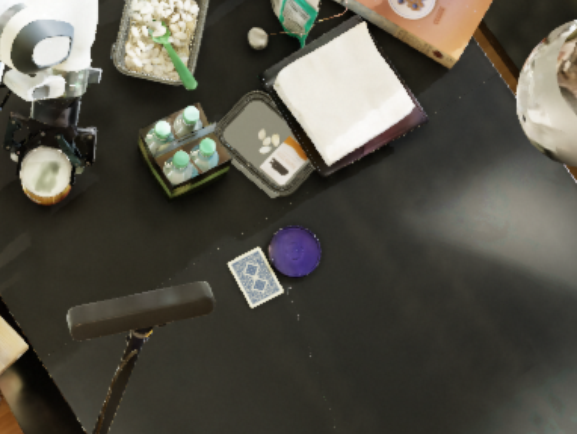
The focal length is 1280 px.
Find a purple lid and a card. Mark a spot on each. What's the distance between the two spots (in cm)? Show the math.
Purple lid: at (292, 259), depth ≈ 217.8 cm
Card: at (248, 275), depth ≈ 217.1 cm
Offset across the image ≈ 8.0 cm
Depth offset = 217.8 - 217.1 = 0.7 cm
Distance = sqrt(offset across the image^2 + depth offset^2) = sqrt(8.0^2 + 0.7^2) = 8.0 cm
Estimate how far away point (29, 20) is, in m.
1.854
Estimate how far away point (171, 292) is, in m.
1.506
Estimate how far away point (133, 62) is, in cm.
218.1
